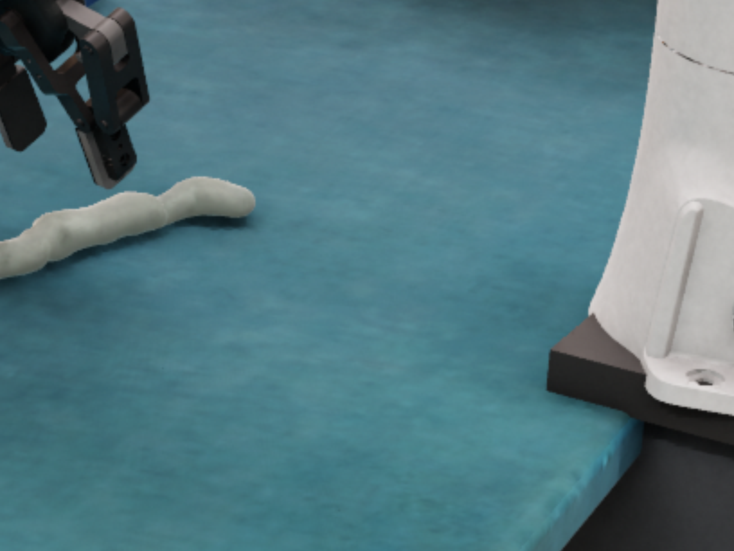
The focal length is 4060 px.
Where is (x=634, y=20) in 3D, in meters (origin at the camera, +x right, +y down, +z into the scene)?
(0.148, -0.141, 2.259)

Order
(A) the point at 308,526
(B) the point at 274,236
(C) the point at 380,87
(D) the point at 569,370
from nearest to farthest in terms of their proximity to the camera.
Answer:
(A) the point at 308,526, (D) the point at 569,370, (B) the point at 274,236, (C) the point at 380,87

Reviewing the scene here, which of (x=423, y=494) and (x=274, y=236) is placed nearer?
(x=423, y=494)

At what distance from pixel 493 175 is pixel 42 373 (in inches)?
13.26

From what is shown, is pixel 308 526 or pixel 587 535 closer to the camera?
pixel 308 526

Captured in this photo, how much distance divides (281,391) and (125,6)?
49.3cm

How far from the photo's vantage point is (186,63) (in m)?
2.149

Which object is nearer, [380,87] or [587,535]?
[587,535]

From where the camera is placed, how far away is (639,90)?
2.158m

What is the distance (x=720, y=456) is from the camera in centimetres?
179.3

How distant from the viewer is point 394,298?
1.886 meters

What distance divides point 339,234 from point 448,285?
74 mm

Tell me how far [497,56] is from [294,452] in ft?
1.678

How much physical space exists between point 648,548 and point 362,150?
1.052 feet

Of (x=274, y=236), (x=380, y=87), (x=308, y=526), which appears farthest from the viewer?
(x=380, y=87)

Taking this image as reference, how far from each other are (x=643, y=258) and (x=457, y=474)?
143mm

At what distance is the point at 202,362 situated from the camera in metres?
1.806

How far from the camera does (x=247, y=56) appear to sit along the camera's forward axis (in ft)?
7.104

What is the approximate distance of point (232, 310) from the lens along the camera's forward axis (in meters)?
1.860

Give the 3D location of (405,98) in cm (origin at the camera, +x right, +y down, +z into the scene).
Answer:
(2.0, -9.3, 212.5)

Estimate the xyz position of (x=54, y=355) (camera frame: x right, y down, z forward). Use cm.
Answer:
(-13.9, 3.6, 180.2)

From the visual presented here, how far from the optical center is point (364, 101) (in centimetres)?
211.6

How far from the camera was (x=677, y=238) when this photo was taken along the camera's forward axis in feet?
5.776
